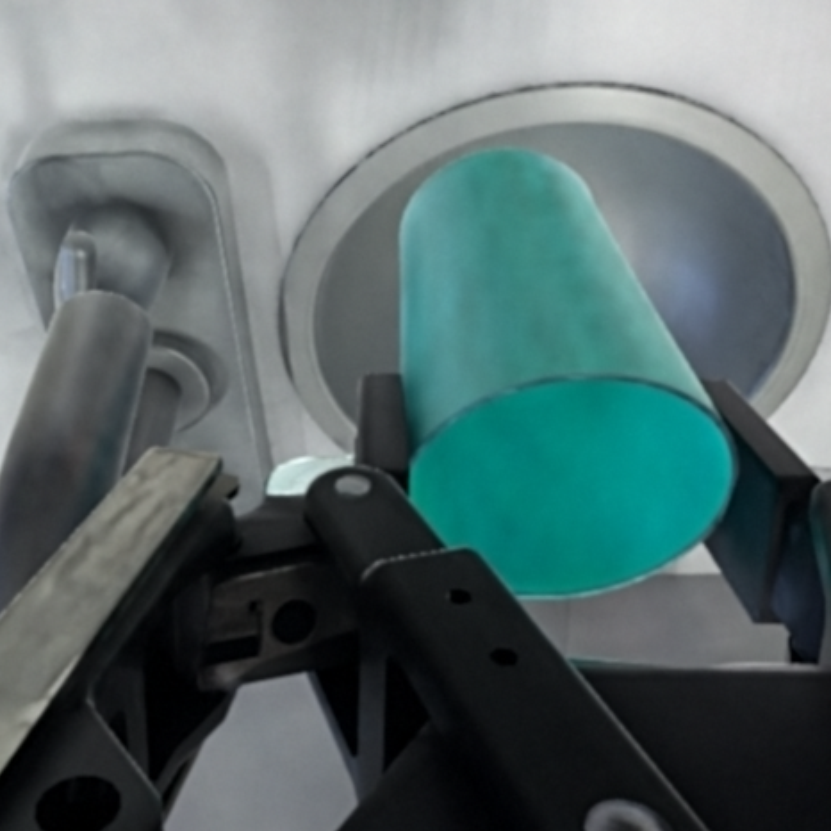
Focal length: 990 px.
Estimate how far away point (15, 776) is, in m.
0.074
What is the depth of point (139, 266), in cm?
24.8
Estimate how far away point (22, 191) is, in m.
0.260
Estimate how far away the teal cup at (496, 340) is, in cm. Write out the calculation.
Real span ≈ 7.7 cm
Edges: (412, 197), (638, 581)
Apparent span = sqrt((638 - 412)^2 + (581 - 197)^2) = 446 px
Depth = focal length * real span / apparent span = 990 * 7.7 / 446 = 17.1 cm
